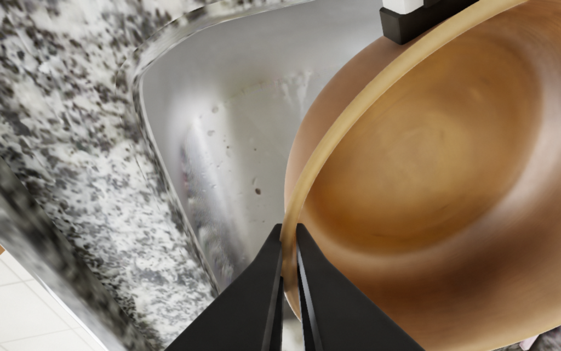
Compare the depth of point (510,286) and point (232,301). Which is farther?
Point (510,286)
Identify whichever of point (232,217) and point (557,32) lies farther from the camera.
Point (232,217)
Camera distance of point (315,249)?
0.086 meters
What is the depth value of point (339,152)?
0.153 meters
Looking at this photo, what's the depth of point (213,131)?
0.309 meters
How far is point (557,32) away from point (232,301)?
0.170 meters
